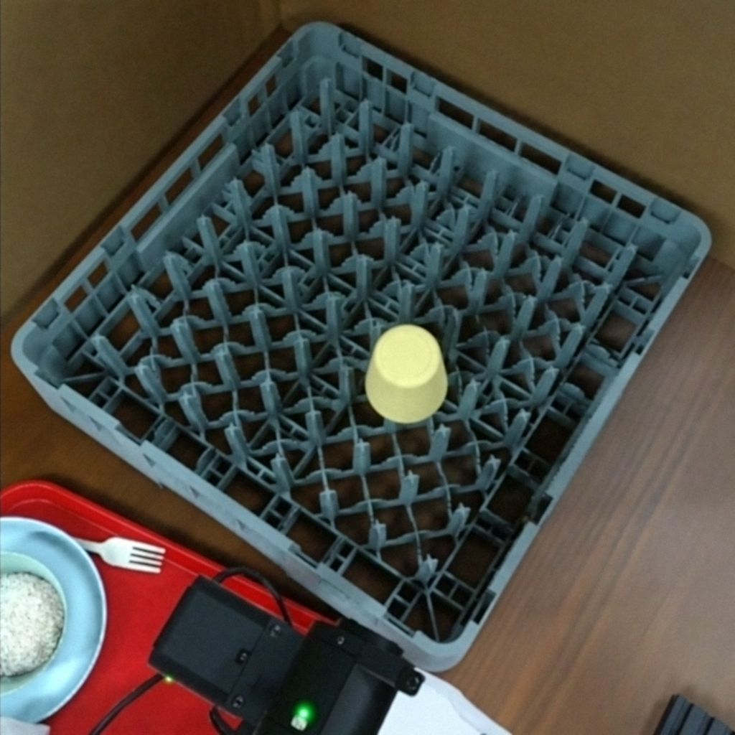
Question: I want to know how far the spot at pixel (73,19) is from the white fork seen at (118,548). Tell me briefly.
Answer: Approximately 47.8cm.

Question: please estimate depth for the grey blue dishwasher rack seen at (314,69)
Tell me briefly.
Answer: 96.8cm or so.

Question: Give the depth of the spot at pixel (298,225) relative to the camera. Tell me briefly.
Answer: Roughly 94.3cm from the viewpoint.

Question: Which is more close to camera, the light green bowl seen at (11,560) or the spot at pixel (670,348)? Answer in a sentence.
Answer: The light green bowl seen at (11,560) is closer to the camera.

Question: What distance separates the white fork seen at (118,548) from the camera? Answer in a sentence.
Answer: I'd estimate 79.7cm.

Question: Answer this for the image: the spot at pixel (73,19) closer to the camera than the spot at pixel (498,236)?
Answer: Yes.

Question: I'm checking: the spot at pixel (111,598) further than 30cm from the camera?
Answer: Yes.

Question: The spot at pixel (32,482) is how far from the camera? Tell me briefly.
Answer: Roughly 80.9cm from the viewpoint.

